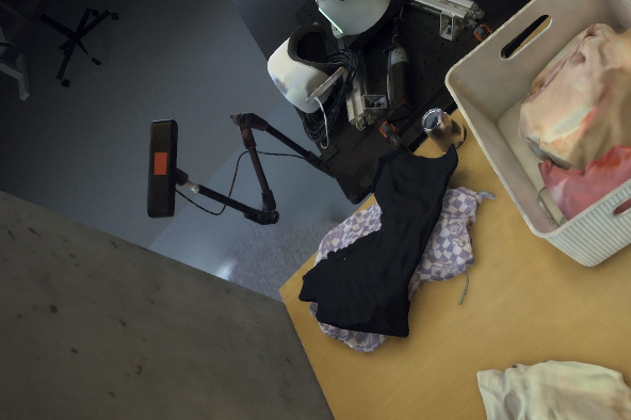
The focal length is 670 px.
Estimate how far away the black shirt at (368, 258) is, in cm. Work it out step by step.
Actual size: about 33.7 cm
Opposite edges: (348, 330), (400, 149)
Size in pixels = sqrt((400 - 348)^2 + (330 - 149)^2) = 188 px
Depth = focal length * actual size / size in pixels = 670 * 33.7 / 188 = 120.1 cm
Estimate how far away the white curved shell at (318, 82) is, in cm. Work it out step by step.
Actual size: about 13.7 cm
Opposite edges: (291, 103), (344, 64)
Size in pixels = sqrt((344 - 291)^2 + (103 - 64)^2) = 66 px
Depth = focal length * actual size / size in pixels = 670 * 13.7 / 66 = 139.1 cm
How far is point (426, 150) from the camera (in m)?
1.298
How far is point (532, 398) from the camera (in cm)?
94.1
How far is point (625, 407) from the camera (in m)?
0.890
